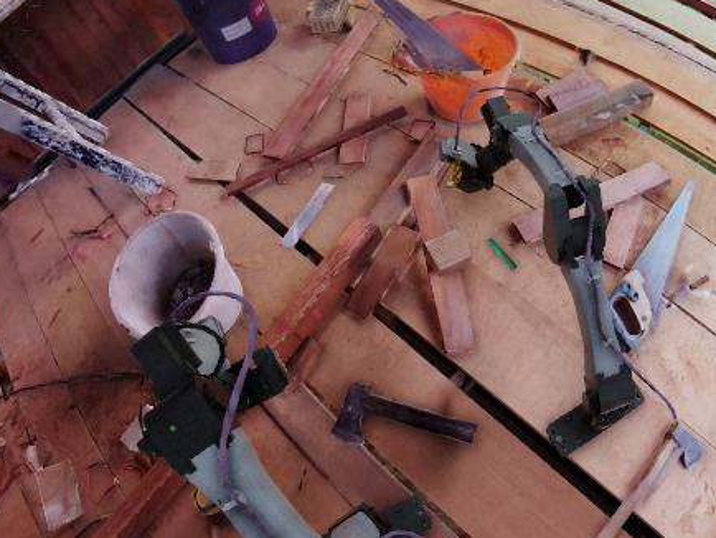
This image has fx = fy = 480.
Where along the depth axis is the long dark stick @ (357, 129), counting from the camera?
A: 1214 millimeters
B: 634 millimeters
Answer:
A
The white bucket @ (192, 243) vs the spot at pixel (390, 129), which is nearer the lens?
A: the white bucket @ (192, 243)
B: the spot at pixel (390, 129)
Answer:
A
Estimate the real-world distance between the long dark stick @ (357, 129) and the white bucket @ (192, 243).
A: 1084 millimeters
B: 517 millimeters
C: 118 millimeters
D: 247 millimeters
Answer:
B
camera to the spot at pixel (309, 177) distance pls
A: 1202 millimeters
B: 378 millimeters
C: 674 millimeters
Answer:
A
